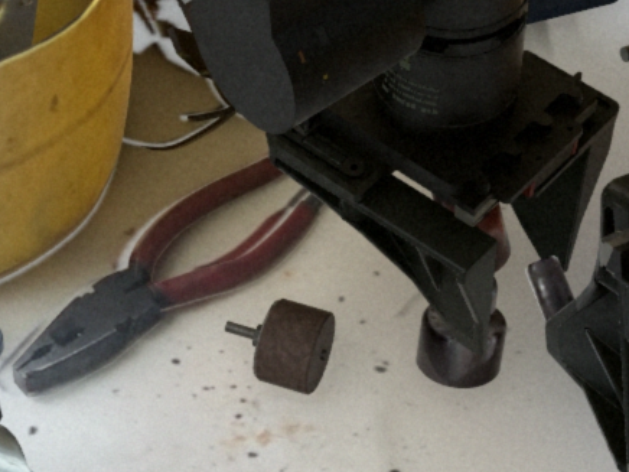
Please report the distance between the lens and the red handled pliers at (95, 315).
The red handled pliers at (95, 315) sits about 83.7 cm away.

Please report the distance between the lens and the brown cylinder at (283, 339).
The brown cylinder at (283, 339) sits about 80.2 cm away.

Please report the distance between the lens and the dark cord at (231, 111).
The dark cord at (231, 111) sits about 94.3 cm away.

